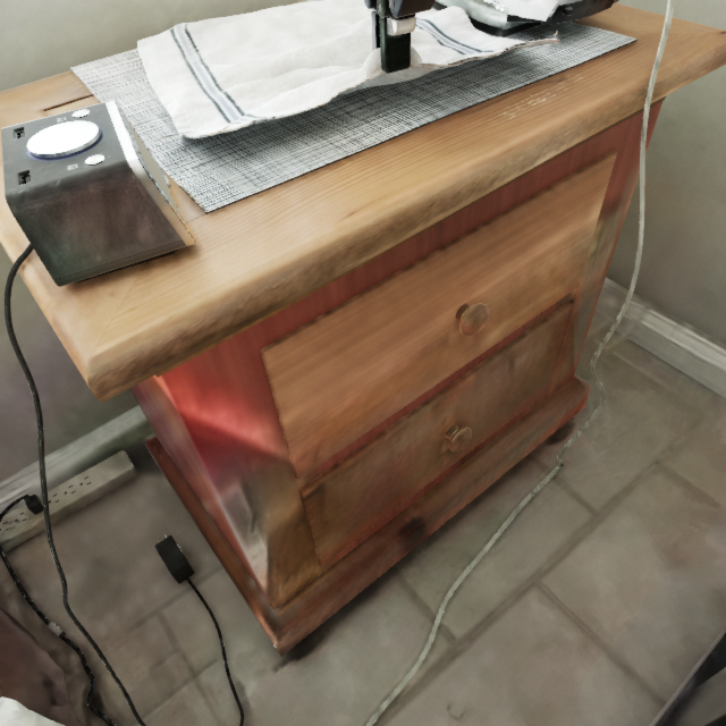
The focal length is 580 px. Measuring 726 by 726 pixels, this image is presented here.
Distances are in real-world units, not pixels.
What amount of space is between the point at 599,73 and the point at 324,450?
0.422m

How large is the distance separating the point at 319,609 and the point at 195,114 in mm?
582

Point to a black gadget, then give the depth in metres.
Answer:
(74, 171), 0.304 metres

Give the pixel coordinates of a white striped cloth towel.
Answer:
(238, 86)

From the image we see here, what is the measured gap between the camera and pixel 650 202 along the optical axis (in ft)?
3.305

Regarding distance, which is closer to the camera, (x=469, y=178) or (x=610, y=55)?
(x=469, y=178)

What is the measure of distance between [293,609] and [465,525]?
0.308 m

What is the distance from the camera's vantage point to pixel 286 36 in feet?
1.905

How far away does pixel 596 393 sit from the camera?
1052 millimetres

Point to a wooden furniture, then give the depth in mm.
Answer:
(467, 424), 753 mm

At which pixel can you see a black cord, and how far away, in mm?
(51, 626), 812 mm

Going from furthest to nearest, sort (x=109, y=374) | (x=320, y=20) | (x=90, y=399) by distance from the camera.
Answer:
(x=90, y=399)
(x=320, y=20)
(x=109, y=374)

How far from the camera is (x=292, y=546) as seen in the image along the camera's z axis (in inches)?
25.34

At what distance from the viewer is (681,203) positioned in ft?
3.162

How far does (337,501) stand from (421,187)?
0.375m

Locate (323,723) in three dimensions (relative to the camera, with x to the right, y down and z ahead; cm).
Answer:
(-4.9, 45.3, 72.5)

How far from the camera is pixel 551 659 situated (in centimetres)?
75.9

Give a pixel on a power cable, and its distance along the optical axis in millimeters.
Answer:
(57, 562), 441 millimeters

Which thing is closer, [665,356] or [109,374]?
[109,374]

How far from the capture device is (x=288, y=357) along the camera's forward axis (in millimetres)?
450

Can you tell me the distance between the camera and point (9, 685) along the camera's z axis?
0.648 metres

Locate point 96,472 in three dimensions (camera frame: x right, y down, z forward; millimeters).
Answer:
(-444, 183, 963)

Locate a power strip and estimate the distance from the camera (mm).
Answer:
[89, 490], 940 mm
